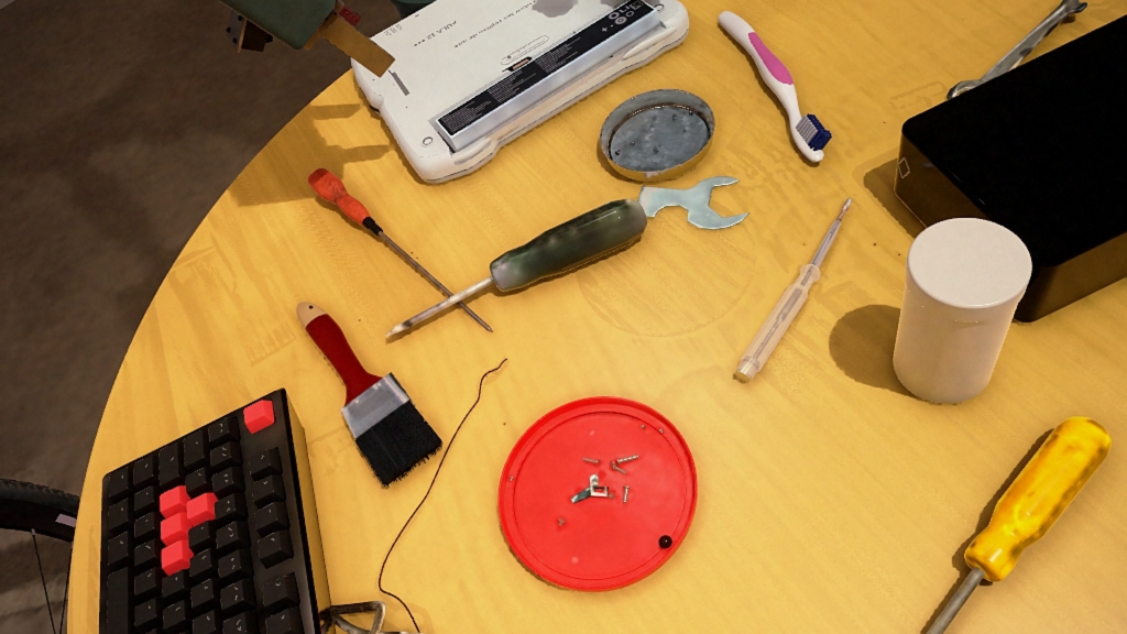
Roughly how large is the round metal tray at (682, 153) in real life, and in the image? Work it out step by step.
True span ≈ 8.8 cm
Edge pixels: (600, 135), (712, 135)
Apparent span = 712 − 600 = 112 px
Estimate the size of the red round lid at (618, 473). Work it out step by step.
True span ≈ 12.1 cm
Edge pixels: (527, 565), (670, 422)
Apparent span = √((670 − 527)² + (565 − 422)²) = 202 px
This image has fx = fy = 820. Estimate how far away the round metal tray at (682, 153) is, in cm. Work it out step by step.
Depth = focal length × true span ÷ apparent span = 820 × 8.8 ÷ 112 = 64.4 cm
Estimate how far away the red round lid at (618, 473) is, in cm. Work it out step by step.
Depth = focal length × true span ÷ apparent span = 820 × 12.1 ÷ 202 = 49.1 cm
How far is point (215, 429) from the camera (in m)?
0.534
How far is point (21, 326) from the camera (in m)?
1.857
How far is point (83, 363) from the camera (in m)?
1.742
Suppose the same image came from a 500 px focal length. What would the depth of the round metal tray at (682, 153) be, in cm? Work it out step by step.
Depth = focal length × true span ÷ apparent span = 500 × 8.8 ÷ 112 = 39.3 cm
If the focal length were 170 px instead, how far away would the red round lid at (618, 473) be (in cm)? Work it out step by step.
Depth = focal length × true span ÷ apparent span = 170 × 12.1 ÷ 202 = 10.2 cm
